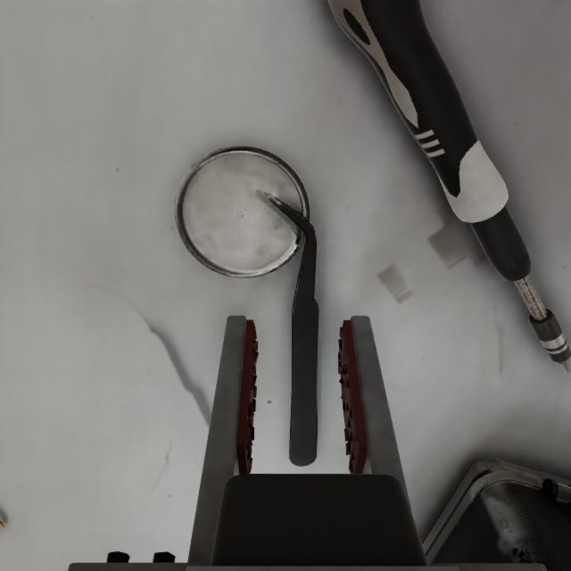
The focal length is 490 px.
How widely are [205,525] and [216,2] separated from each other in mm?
125

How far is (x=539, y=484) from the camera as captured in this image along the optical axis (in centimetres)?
17.0

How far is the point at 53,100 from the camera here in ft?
0.45

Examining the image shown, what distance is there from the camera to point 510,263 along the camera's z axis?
14.1 centimetres

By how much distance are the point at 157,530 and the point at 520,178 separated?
0.19m

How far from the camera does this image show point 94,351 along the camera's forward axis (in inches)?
6.58

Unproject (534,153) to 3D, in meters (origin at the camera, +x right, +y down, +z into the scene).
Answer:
(0.072, -0.038, 0.141)

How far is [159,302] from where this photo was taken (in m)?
0.16

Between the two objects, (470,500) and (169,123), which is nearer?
(169,123)

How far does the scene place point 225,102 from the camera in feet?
0.45

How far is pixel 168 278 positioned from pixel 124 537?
0.12 meters

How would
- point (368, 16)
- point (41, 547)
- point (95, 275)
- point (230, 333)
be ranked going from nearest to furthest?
point (368, 16) → point (230, 333) → point (95, 275) → point (41, 547)

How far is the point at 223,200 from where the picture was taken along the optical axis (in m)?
0.14

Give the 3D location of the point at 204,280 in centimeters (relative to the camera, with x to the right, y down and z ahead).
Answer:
(-2.6, -0.2, 15.7)

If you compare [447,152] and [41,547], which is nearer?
[447,152]

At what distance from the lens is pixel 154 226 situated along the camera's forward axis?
150 millimetres

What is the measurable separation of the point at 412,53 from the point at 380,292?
0.07m
